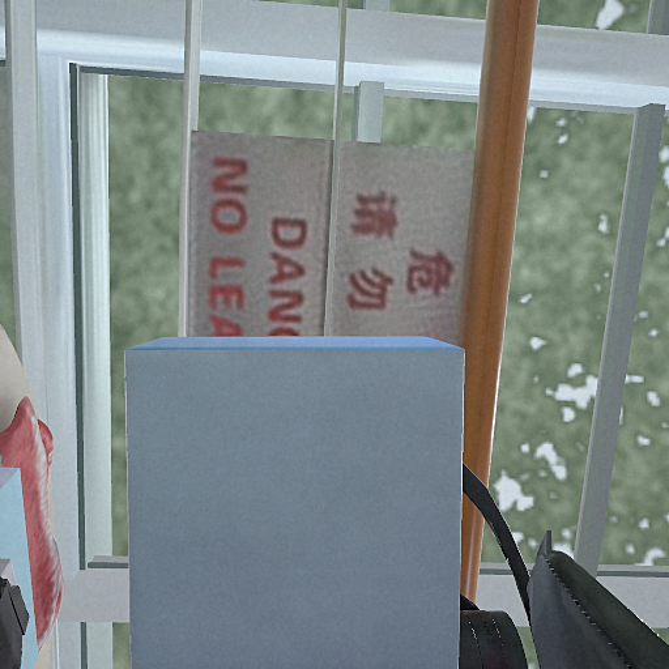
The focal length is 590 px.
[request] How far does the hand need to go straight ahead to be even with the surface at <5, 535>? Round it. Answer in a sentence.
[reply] Ignoring sideways offset, the surface at <5, 535> is ahead of the fingertips along the gripper's pointing direction by 0.20 meters.
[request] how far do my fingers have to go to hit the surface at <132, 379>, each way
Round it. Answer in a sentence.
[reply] Measured from the fingertips in the gripper frame, the surface at <132, 379> lies 0.02 meters to the left, 0.04 meters up and 0.01 meters forward.
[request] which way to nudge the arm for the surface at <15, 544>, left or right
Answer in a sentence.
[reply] From the hand's current position, the surface at <15, 544> is to the left.
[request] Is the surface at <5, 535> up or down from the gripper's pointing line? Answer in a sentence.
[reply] For pointing at the surface at <5, 535>, the required vertical shift in gripper coordinates is down.
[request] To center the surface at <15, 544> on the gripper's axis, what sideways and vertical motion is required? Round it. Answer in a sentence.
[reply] Aligning the claw with the surface at <15, 544> in the gripper's own frame takes 0.19 meters to the left and 0.23 meters down.
